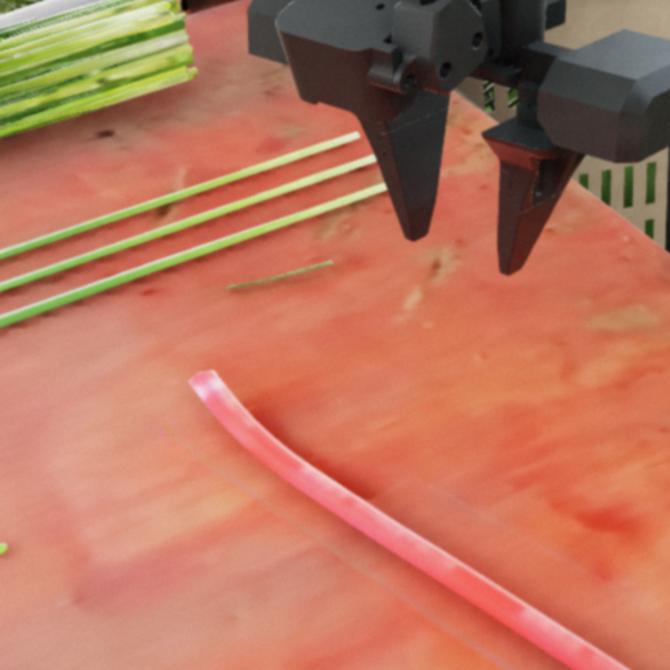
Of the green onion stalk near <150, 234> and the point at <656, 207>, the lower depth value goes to the green onion stalk near <150, 234>.
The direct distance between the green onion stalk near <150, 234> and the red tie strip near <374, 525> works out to 233 millimeters.
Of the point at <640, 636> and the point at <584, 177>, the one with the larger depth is the point at <584, 177>.
